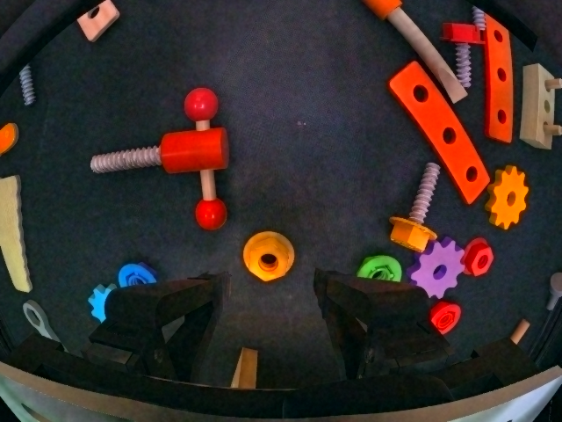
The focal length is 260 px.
1. Side offset from my fingertips to the orange strip at (402, 85)?
A: 3.2 inches to the left B: 3.2 inches to the right
B
2. Which is nearer the gripper, the yellow nut at (264, 241) or the short cream block at (538, 136)?
A: the short cream block B: the yellow nut
B
3. The yellow gear at (505, 211): left or right of the hand?
A: right B: left
A
4. What's the spacing between the jaw tips and the spot at pixel (447, 222)?
A: 5.4 inches B: 2.8 inches
A
5. The orange strip at (402, 85) — how far ahead of the fingertips along the approach axis?
A: 2.1 inches B: 0.9 inches
B
6. gripper pushed 0.4 inches where it points... still short of the yellow gear at (505, 211)?
A: Yes B: No
A
7. Please estimate how far the spot at pixel (236, 167) lies ahead of the gripper tips along its pointing axis.
A: 1.1 inches B: 0.7 inches C: 1.7 inches
A
8. What is the fingertip distance to the spot at pixel (58, 71)?
A: 5.5 inches B: 9.1 inches
B
